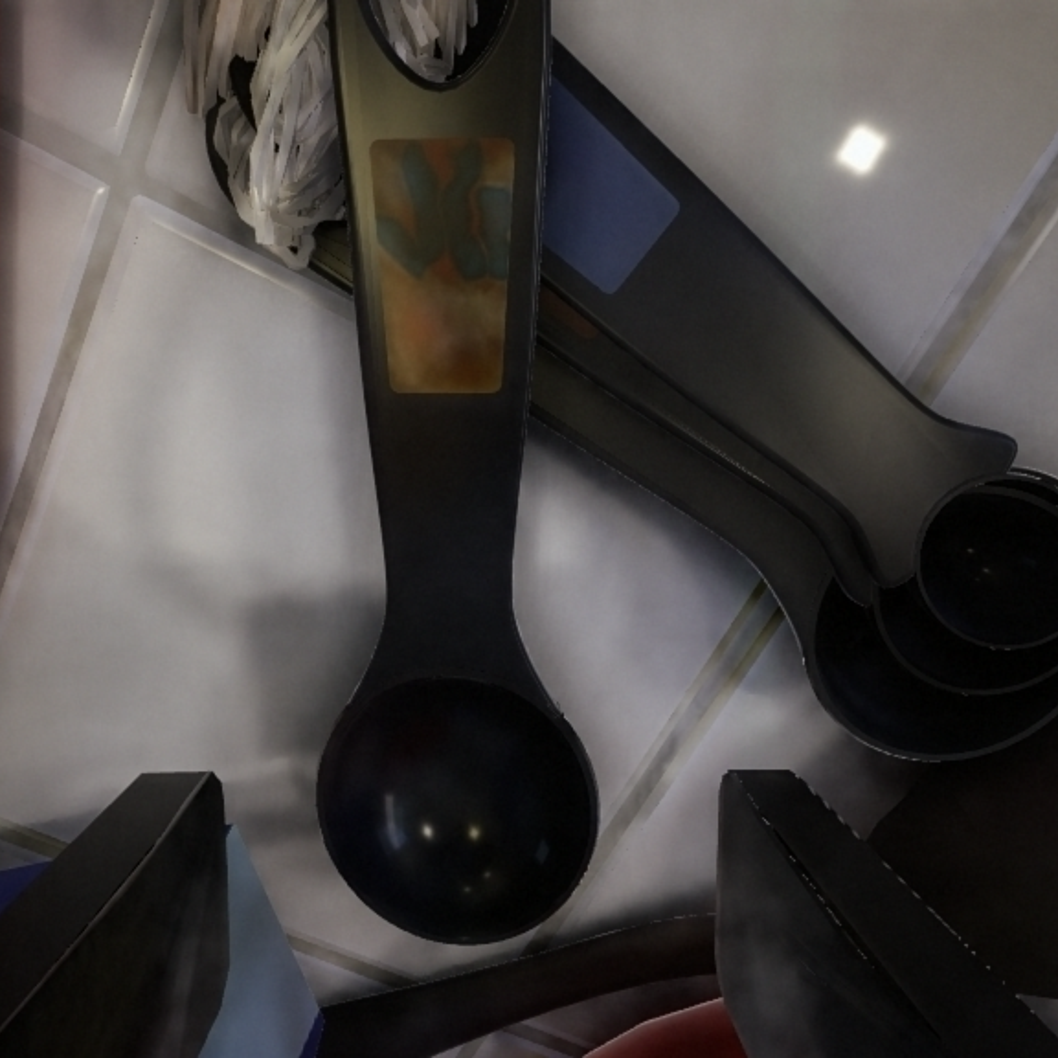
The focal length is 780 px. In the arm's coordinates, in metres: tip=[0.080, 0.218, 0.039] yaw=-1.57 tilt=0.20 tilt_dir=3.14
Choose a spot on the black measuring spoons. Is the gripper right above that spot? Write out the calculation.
Black measuring spoons: pixel (485, 195)
Where the gripper would land: (470, 676)
Error right in the image: about 0.002 m
Error up in the image: about 0.061 m
Image right, in the arm's axes = (cos(yaw), sin(yaw)) = (cos(-1.57), sin(-1.57)) = (0.001, -1.000)
Image up, in the arm's axes = (-sin(yaw), cos(yaw)) = (1.000, 0.001)
Move = error right * image right + error up * image up = 0.002 * (0.001, -1.000) + 0.061 * (1.000, 0.001) = (0.061, -0.002) m
Goal = tip + move = (0.080, 0.218) + (0.061, -0.002) = (0.141, 0.216) m
Distance to move = sqrt(0.061^2 + (-0.002)^2) = 0.061 m
Lined up (within 0.02 m)? 0.061 >= 0.02, so no
